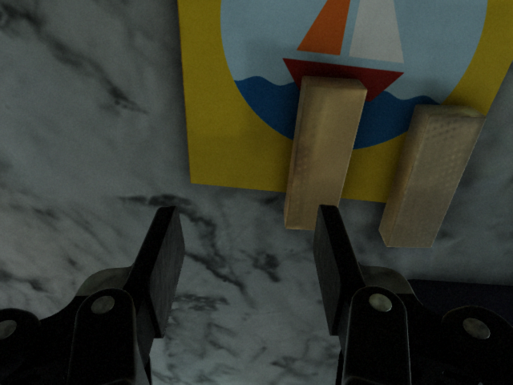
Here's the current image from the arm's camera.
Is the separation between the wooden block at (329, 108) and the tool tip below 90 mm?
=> Yes
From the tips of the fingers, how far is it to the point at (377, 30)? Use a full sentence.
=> Measured from the fingertips, the point at (377, 30) is 92 mm away.
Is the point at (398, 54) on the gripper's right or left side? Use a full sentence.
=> To bring the tool in line with the point at (398, 54), nudge it right.
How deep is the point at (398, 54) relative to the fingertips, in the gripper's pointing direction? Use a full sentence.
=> Depth-wise, along the approach, the point at (398, 54) lies in front of the fingers by 52 mm.
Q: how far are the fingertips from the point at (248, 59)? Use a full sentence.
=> Right now, the point at (248, 59) is 69 mm from the gripper tips.
